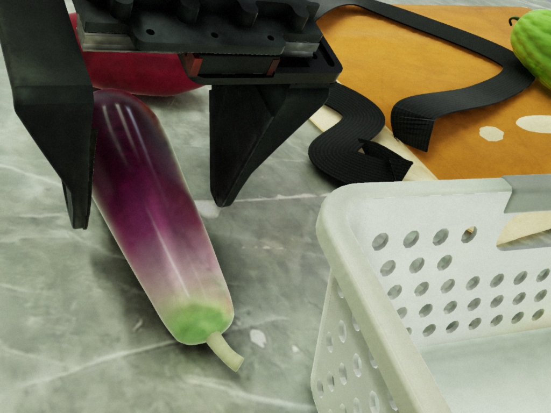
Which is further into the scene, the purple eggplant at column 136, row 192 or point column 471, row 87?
point column 471, row 87
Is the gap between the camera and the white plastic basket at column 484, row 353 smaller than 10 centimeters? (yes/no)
no
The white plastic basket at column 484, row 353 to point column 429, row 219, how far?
about 8.6 centimeters
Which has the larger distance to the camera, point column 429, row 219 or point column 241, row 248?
point column 241, row 248
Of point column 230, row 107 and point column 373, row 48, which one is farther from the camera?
point column 373, row 48
